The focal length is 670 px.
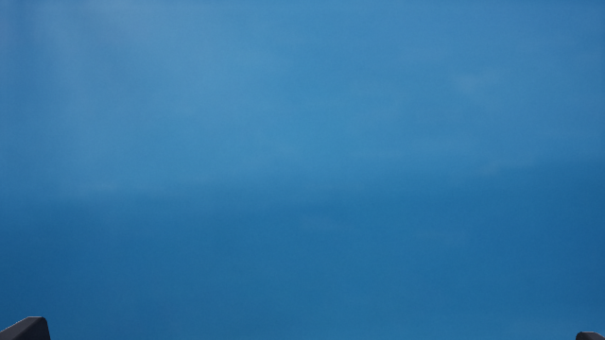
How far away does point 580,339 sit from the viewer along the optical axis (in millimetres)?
110

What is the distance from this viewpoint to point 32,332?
106mm

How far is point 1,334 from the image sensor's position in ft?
0.334

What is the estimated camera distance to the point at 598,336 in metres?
0.107

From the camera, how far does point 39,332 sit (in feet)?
0.358

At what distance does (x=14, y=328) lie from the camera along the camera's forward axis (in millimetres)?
105

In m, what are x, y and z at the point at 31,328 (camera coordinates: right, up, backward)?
(-0.043, -0.025, -0.106)

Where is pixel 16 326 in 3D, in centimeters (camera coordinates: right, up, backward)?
(-4.5, -2.5, -10.6)

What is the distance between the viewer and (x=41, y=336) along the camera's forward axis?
11.0 centimetres

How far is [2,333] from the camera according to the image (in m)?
0.102

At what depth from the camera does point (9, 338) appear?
100 mm
